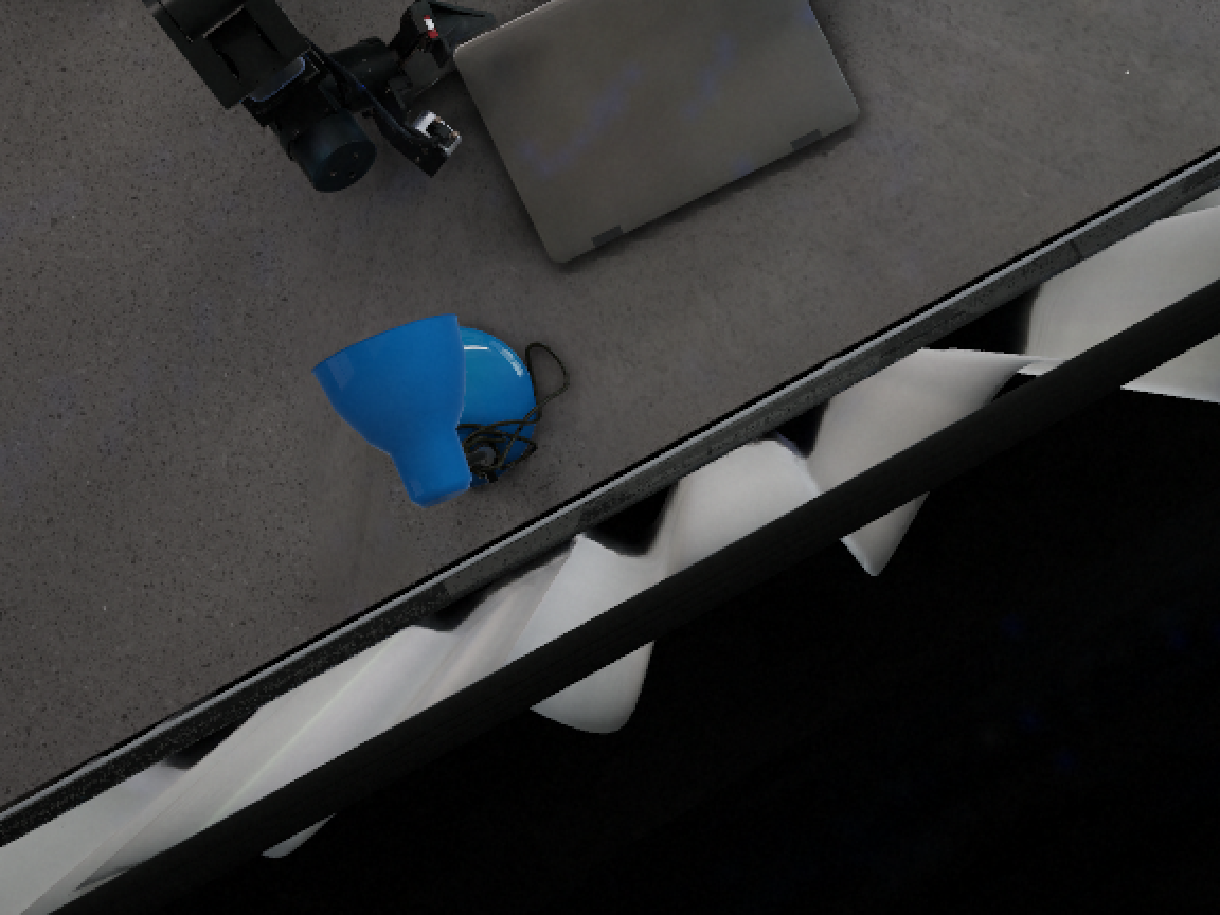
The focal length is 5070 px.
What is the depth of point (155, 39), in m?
4.499
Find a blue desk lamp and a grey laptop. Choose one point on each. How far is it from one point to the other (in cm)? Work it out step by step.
Blue desk lamp: pixel (454, 386), depth ≈ 414.6 cm
Grey laptop: pixel (579, 92), depth ≈ 448.4 cm
Gap in the image plane ≈ 27.9 cm
Depth gap = 448.4 - 414.6 = 33.8 cm
Total distance = sqrt(gap in the image plane^2 + depth gap^2) = sqrt(27.9^2 + 33.8^2) = 43.8 cm
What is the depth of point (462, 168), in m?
4.508
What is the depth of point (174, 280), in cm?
450.5
